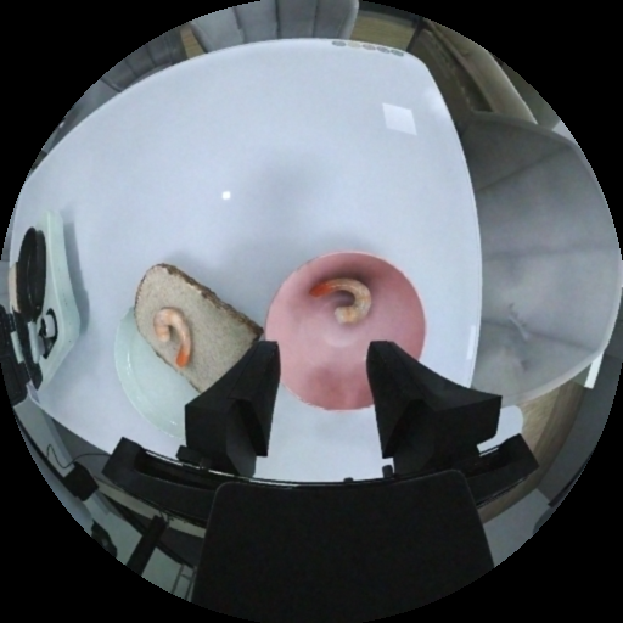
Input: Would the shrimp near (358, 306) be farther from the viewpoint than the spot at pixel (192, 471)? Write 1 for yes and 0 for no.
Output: 1
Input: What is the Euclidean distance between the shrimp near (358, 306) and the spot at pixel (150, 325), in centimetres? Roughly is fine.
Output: Roughly 21 centimetres.
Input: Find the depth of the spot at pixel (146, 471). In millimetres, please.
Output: Roughly 46 millimetres.
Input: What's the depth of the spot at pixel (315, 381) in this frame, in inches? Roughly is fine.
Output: Roughly 8 inches.
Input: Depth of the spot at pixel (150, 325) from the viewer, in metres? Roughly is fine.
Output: Roughly 0.18 metres.
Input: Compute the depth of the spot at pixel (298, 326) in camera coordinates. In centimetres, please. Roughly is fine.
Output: Roughly 20 centimetres.
